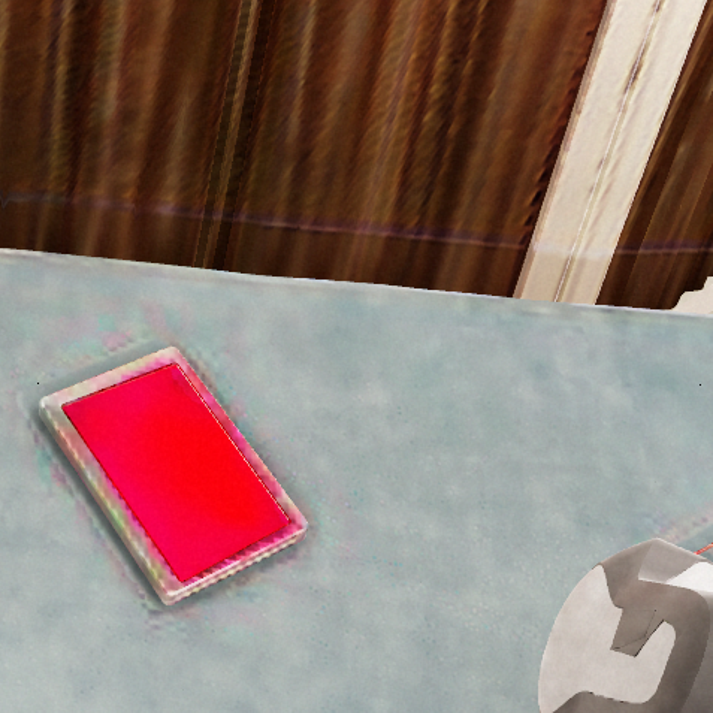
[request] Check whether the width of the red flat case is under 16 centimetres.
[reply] Yes.
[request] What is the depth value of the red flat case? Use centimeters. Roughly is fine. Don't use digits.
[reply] One hundred seventy-two centimetres.
